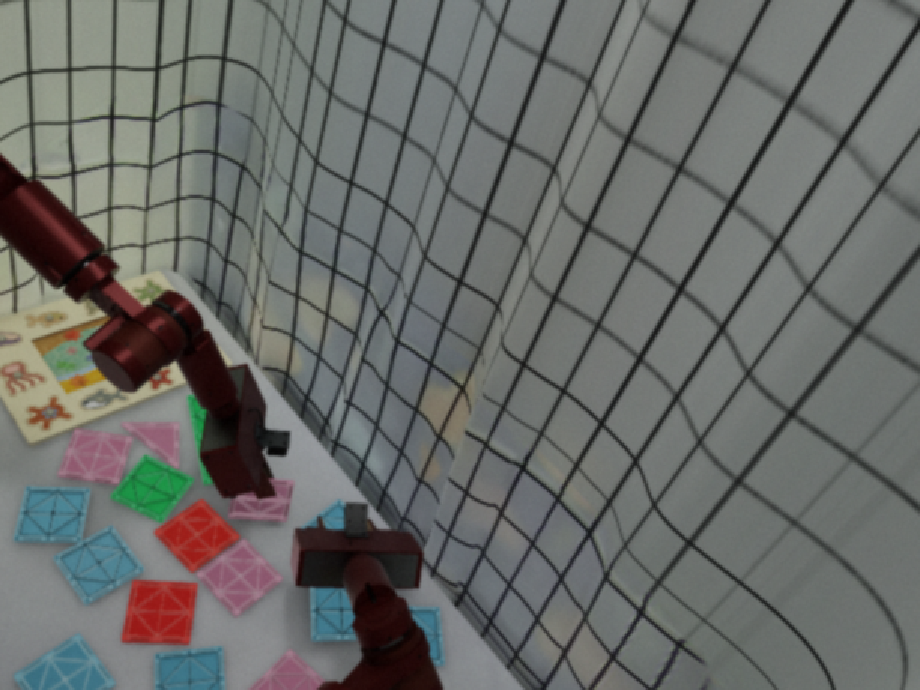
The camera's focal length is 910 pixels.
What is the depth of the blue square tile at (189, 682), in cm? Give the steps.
Actual size ≈ 7.5 cm
Edge pixels: (154, 685), (225, 681)
Apparent size = √((225 − 154)² + (685 − 681)²) = 71 px
Depth = focal length × actual size ÷ apparent size = 910 × 7.5 ÷ 71 = 96.1 cm
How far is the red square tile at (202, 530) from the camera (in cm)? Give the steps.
Actual size ≈ 7.4 cm
Edge pixels: (172, 553), (220, 517)
Apparent size = √((220 − 172)² + (553 − 517)²) = 60 px
Depth = focal length × actual size ÷ apparent size = 910 × 7.4 ÷ 60 = 112.2 cm
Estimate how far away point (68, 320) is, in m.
1.326
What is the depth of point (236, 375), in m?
1.099
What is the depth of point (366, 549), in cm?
103.2
